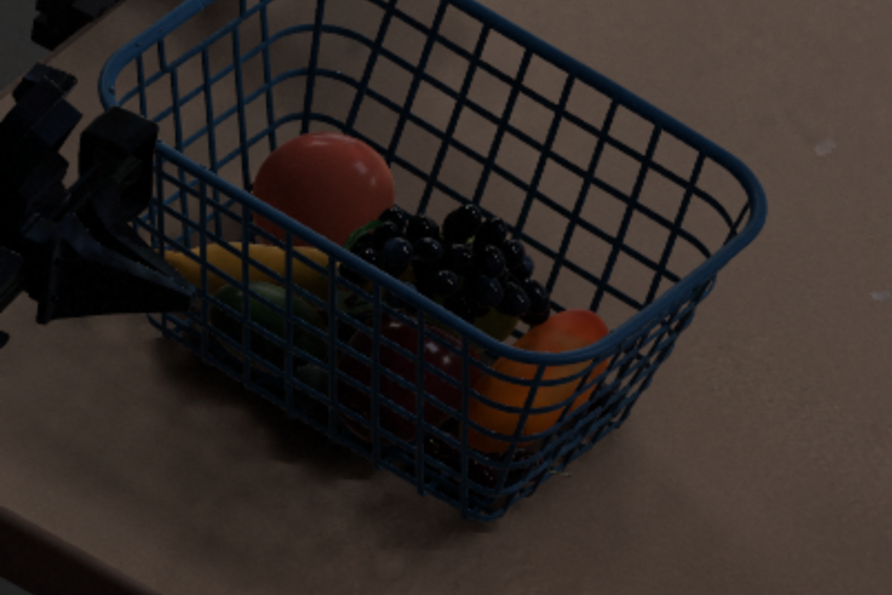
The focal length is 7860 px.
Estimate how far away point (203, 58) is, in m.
4.456
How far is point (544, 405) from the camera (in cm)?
443.6
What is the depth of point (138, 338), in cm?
447.8
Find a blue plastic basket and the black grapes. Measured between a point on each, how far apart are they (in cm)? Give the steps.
Blue plastic basket: pixel (611, 343), depth ≈ 428.8 cm
Black grapes: pixel (515, 294), depth ≈ 443.1 cm
Gap in the image plane ≈ 6.9 cm
Depth gap = 443.1 - 428.8 = 14.3 cm
Distance = √(gap in the image plane² + depth gap²) = √(6.9² + 14.3²) = 15.9 cm
